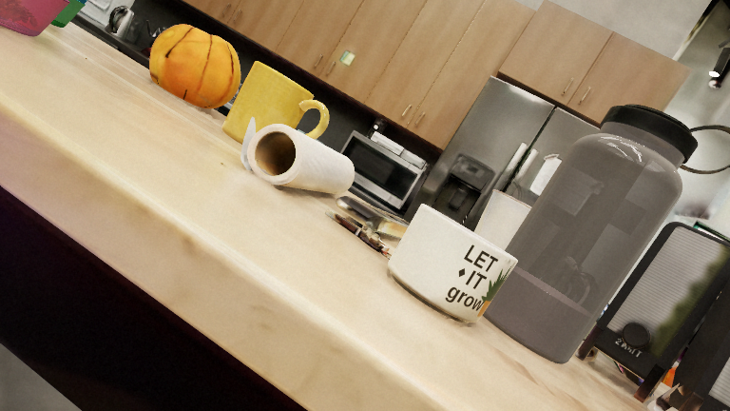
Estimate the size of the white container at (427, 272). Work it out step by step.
Real size ≈ 7.5 cm
Edge pixels: (401, 239), (495, 295)
Size in the image = √((495 - 401)² + (295 - 239)²) = 109 px
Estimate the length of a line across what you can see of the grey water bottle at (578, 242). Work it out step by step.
Real size ≈ 19.0 cm
Edge pixels: (514, 339), (651, 134)
Size in the image = √((651 - 514)² + (339 - 134)²) = 247 px
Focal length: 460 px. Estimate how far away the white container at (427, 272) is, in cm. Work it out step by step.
Depth = focal length × real size / size in the image = 460 × 7.5 / 109 = 31.7 cm
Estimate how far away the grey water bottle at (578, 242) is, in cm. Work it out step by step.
Depth = focal length × real size / size in the image = 460 × 19.0 / 247 = 35.4 cm
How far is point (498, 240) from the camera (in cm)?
59.9
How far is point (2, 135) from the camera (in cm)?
22.2
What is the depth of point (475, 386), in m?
0.21
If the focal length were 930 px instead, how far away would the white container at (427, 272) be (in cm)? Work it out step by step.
Depth = focal length × real size / size in the image = 930 × 7.5 / 109 = 64.0 cm
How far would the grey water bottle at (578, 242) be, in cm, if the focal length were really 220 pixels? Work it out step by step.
Depth = focal length × real size / size in the image = 220 × 19.0 / 247 = 16.9 cm
